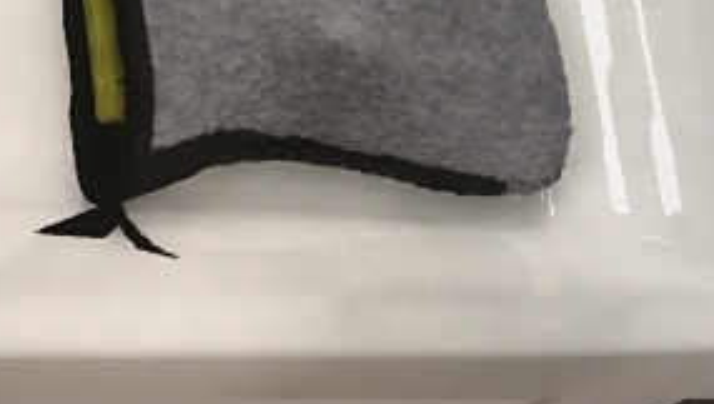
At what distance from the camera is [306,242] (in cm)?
99.2

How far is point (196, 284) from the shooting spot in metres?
0.946

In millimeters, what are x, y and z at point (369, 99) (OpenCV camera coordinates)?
(4, -29, 992)

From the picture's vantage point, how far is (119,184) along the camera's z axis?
0.955 m

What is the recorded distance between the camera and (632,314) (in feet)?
3.280

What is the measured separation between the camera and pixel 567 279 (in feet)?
3.321

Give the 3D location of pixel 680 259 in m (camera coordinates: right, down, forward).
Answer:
(0.096, 0.017, 1.039)

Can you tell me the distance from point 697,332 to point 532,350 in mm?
53

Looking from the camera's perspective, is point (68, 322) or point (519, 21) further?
point (519, 21)

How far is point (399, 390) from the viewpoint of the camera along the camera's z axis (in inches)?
39.43

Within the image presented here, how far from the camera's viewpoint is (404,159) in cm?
100.1

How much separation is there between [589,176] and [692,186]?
1.20 inches

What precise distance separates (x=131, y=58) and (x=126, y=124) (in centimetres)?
1.8

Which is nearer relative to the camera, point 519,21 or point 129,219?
point 129,219

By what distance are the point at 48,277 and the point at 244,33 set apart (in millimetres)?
95

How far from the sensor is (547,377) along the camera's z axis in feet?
3.312
